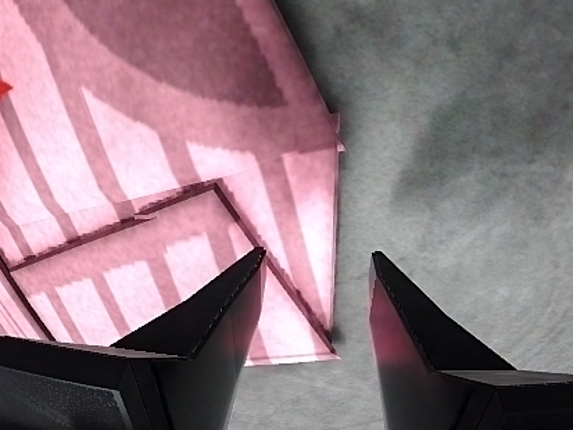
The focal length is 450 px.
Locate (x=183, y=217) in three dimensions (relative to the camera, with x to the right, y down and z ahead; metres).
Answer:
(-0.032, 0.001, 0.139)

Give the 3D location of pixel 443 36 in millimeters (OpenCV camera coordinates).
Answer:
(44, -51, 115)

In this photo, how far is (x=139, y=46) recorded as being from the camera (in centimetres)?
11.4

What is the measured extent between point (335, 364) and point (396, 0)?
0.458 ft

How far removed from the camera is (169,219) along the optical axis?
5.51 inches

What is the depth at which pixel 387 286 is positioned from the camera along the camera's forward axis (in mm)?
103

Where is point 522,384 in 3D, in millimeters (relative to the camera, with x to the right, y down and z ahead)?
(30, 22, 49)

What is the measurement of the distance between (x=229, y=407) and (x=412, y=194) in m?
0.085

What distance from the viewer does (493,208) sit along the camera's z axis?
0.140m

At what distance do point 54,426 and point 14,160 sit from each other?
11.1 centimetres

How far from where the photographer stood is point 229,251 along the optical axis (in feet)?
0.474

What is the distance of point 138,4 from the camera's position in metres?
0.108

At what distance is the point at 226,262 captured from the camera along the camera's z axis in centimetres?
14.7

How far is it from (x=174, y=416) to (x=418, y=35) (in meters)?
0.111

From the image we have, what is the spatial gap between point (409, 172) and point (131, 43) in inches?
3.59

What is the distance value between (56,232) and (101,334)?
0.048 m

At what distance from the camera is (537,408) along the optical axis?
0.046 meters

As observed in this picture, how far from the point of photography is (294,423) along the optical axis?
204mm
